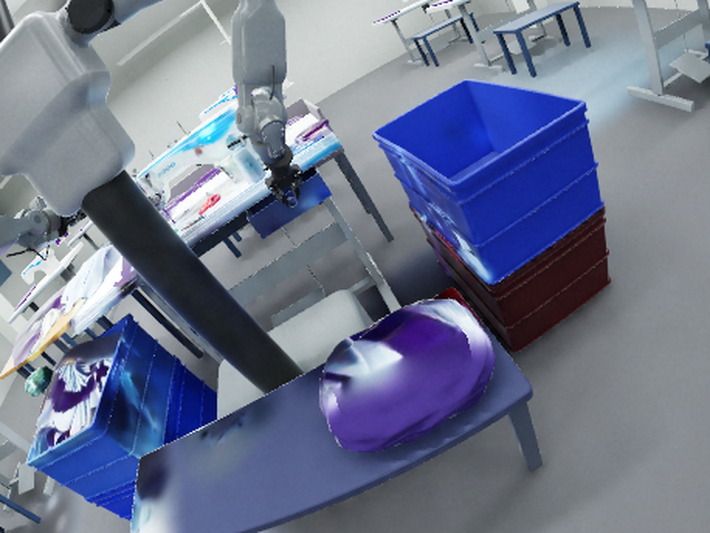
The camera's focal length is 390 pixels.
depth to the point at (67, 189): 61 centimeters
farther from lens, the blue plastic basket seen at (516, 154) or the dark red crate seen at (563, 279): the dark red crate
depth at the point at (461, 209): 81 centimeters
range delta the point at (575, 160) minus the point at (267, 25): 17 centimeters
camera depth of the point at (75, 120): 55 centimeters
